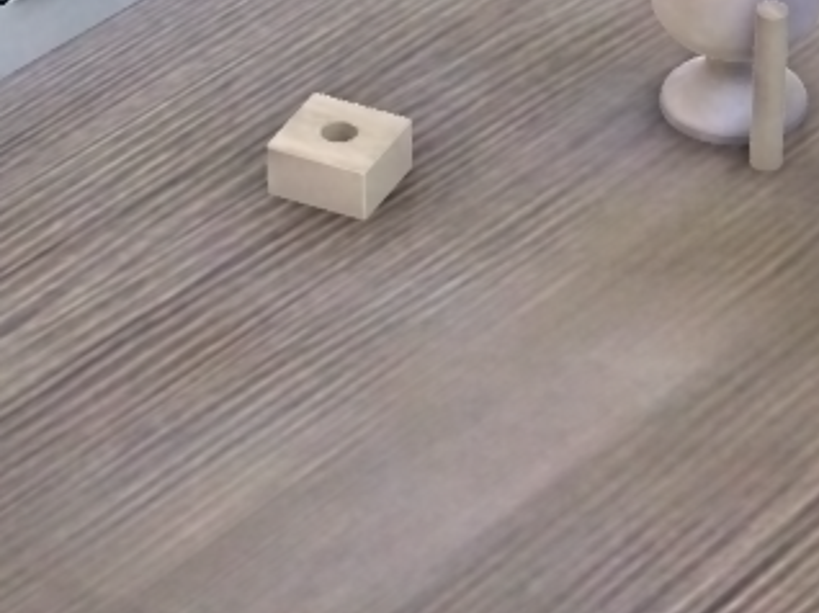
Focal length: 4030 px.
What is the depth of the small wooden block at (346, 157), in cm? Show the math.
Actual size: about 3.8 cm
Opposite edges: (273, 138), (406, 174)
Size in the image = sqrt((406 - 273)^2 + (174 - 138)^2) = 138 px
Distance = focal length * actual size / size in the image = 4030 * 3.8 / 138 = 111.0 cm
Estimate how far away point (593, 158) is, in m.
1.110
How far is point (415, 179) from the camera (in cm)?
109.8
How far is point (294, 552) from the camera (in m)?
0.965
